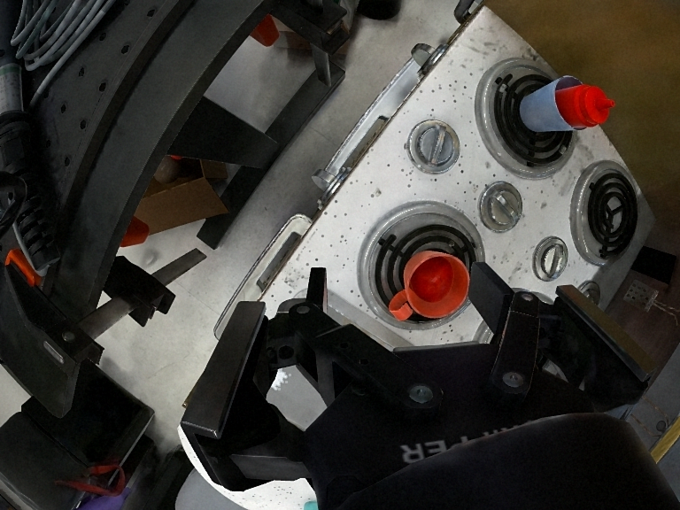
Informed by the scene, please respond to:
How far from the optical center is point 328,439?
6.5cm

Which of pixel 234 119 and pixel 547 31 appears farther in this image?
pixel 234 119

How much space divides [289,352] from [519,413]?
8.2 centimetres

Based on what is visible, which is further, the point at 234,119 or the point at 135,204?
the point at 234,119

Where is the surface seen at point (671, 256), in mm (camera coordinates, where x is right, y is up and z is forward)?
(436, -2, 261)

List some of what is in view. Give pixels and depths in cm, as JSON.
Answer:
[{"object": "dark case", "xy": [71, 481], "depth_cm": 52.2}, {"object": "red squeeze bottle", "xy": [586, 105], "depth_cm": 17.3}, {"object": "coiled grey cable", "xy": [74, 36], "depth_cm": 11.3}, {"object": "hob knob", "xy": [505, 208], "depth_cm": 28.4}, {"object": "stove knob", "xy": [429, 140], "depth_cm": 27.6}, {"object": "blue cup", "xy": [542, 111], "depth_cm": 22.2}]

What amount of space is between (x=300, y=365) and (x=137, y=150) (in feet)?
0.484

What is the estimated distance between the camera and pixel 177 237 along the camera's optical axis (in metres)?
0.864

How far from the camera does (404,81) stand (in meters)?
0.391

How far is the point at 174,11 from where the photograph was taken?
128 millimetres

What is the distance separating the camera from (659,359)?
0.724 feet

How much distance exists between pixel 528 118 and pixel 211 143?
384 mm

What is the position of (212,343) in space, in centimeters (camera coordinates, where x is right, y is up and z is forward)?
(-40.5, -28.1, 94.4)

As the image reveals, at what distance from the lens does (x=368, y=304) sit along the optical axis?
1.027 feet

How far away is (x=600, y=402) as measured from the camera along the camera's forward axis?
6.8 centimetres

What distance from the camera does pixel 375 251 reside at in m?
0.304

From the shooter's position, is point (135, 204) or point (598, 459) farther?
point (135, 204)

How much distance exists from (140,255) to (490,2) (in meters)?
1.044
